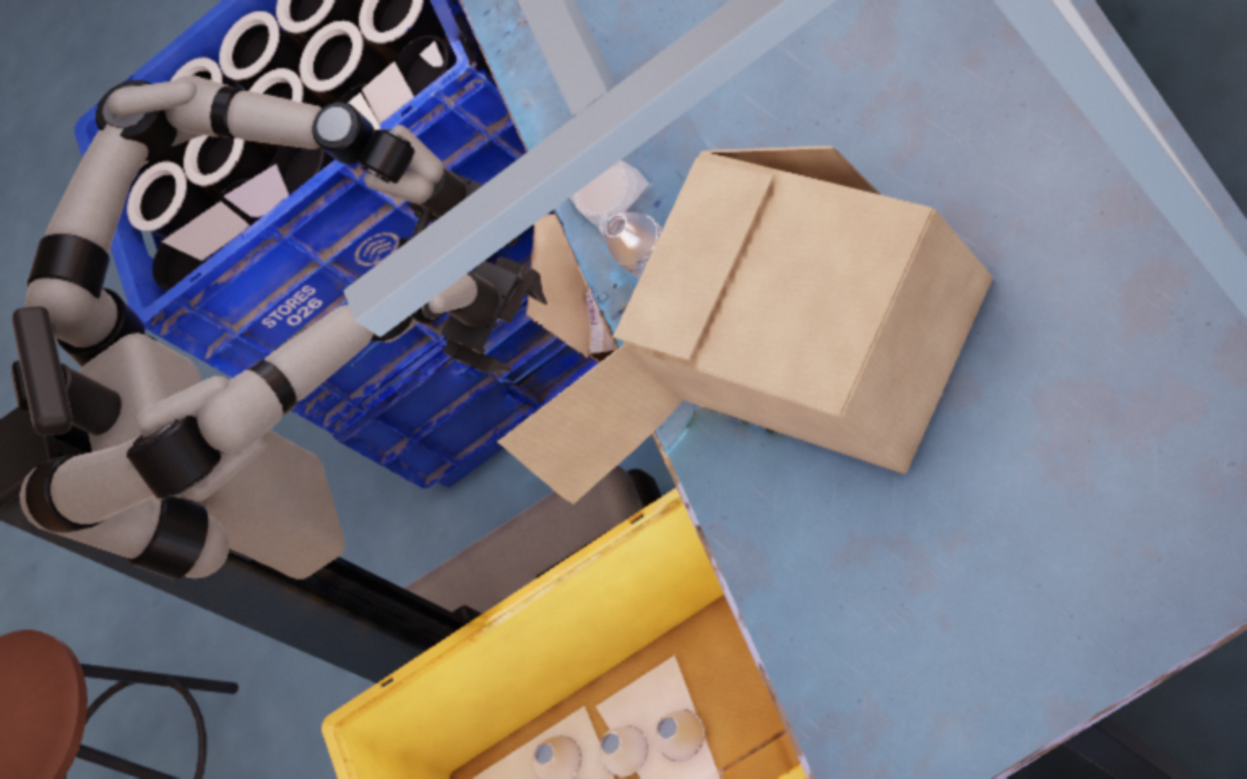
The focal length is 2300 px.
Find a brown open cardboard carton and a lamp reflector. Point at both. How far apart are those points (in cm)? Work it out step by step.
Brown open cardboard carton: pixel (754, 288), depth ≈ 262.0 cm
Lamp reflector: pixel (630, 249), depth ≈ 285.4 cm
Difference in the image plane ≈ 15.1 cm
Depth difference = 285.4 − 262.0 = 23.4 cm
Distance = √(difference in the image plane² + depth difference²) = √(15.1² + 23.4²) = 27.8 cm
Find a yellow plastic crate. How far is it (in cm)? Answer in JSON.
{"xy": [453, 703], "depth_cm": 311.1}
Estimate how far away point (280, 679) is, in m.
4.082
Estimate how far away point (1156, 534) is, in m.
2.443
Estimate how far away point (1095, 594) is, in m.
2.455
